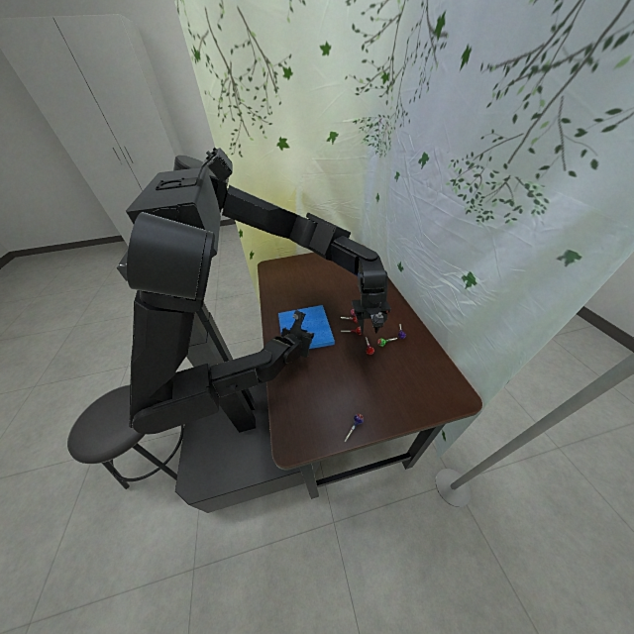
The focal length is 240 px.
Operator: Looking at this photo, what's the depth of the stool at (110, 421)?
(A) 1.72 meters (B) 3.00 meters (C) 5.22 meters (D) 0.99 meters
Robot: D
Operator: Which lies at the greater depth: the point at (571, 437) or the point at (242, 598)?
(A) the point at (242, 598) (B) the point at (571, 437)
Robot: B
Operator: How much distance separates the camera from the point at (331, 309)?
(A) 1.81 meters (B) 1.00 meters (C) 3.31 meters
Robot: B
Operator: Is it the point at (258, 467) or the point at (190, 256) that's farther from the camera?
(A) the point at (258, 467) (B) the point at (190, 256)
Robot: A
